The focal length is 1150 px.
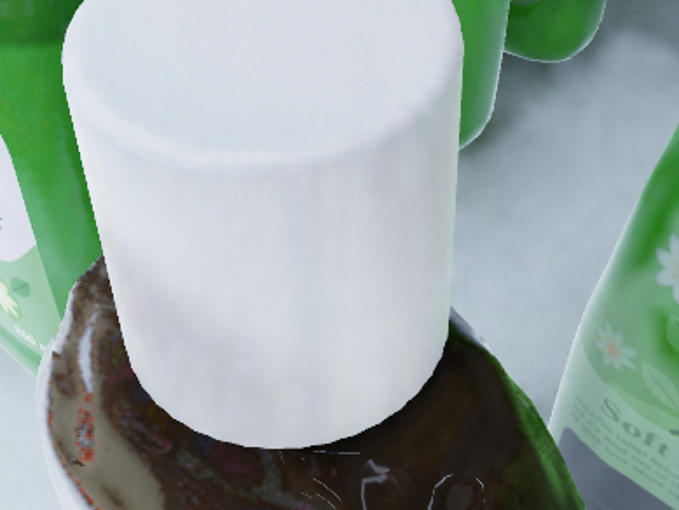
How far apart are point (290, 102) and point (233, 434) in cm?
3.3

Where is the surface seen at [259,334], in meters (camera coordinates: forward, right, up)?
(0.087, -0.006, -0.006)

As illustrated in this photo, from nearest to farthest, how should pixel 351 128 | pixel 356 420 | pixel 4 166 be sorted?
pixel 351 128, pixel 356 420, pixel 4 166

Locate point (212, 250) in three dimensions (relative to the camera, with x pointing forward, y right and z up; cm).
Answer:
(8.2, -0.9, 0.0)

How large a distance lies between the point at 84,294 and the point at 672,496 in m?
0.14

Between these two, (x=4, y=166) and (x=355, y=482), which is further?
(x=4, y=166)

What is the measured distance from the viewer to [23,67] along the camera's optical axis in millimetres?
189

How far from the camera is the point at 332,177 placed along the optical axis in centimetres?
7.7

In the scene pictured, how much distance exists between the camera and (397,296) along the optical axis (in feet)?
0.29

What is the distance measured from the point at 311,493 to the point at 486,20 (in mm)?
216

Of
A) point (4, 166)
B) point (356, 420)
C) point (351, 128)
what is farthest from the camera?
point (4, 166)

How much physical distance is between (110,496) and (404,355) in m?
0.04

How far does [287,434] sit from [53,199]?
0.12 m

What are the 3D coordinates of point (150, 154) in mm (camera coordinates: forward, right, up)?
(77, -13, 7)

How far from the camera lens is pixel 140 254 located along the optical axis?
8.6 cm

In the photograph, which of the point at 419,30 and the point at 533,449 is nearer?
the point at 419,30

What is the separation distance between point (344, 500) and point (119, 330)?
0.03m

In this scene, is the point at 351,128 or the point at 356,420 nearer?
the point at 351,128

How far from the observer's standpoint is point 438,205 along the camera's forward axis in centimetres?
8.8

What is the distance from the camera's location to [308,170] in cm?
7.6

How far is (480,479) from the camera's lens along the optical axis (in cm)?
10.2

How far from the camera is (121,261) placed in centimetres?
9.0

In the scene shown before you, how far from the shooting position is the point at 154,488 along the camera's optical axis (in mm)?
109
